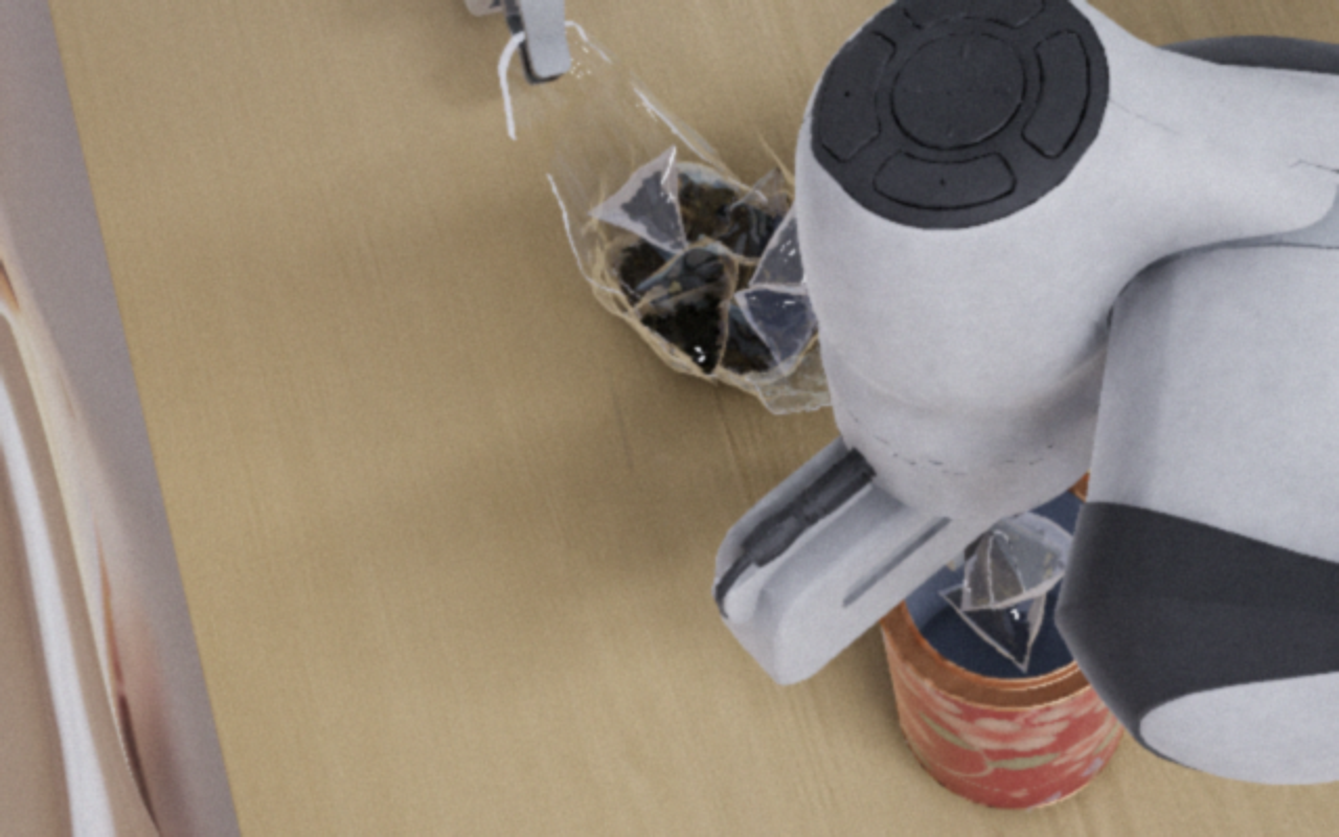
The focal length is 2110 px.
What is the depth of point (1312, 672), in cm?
46.3
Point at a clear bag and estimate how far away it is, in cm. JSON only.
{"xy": [593, 166], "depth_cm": 102.3}
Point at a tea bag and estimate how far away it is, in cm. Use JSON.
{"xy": [697, 181], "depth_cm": 100.2}
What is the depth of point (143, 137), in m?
1.136
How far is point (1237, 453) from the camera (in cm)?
48.1
